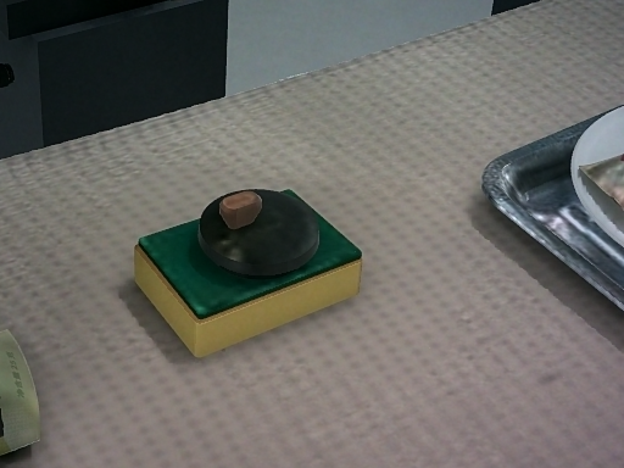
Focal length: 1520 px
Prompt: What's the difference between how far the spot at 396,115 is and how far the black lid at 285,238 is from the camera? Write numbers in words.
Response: seventeen centimetres

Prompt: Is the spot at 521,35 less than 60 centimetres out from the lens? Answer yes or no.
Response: no

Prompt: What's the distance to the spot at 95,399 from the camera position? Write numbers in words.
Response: seventy-three centimetres

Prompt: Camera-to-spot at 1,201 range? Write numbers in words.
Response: eighty-four centimetres

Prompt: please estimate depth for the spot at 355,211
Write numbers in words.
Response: eighty-six centimetres

